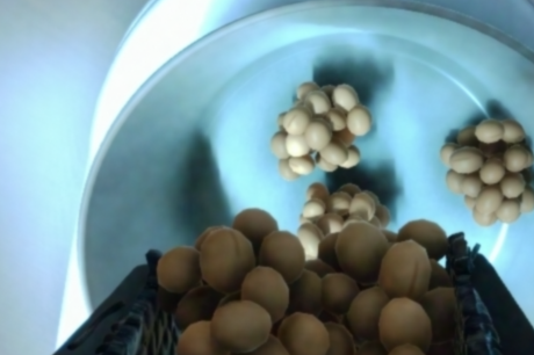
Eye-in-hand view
[request] What is the current distance between the fingertips and pixel (432, 169)? Give it in millimeters.
[reply] Estimated at 86 mm.
[request] In the left-right direction, how far is pixel (286, 195) from the fingers? Give it in millimeters.
[reply] Approximately 12 mm left.
[request] How far must you still advance to be level with pixel (286, 195)? Give it in millimeters.
[reply] 69 mm from the fingertips.
